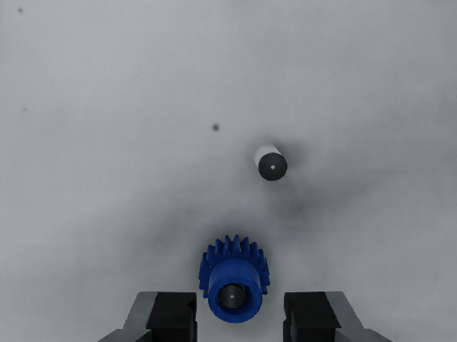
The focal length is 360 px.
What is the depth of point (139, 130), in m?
0.113
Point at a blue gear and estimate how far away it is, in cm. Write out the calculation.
Position in the image: (218, 266)
Endpoints: (234, 238), (234, 323)
Size in pixels = 323 − 238 = 85 px
Actual size ≈ 2.6 cm
Depth = focal length × actual size / size in pixels = 360 × 2.6 / 85 = 11.0 cm
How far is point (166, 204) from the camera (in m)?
0.118
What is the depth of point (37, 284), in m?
0.124
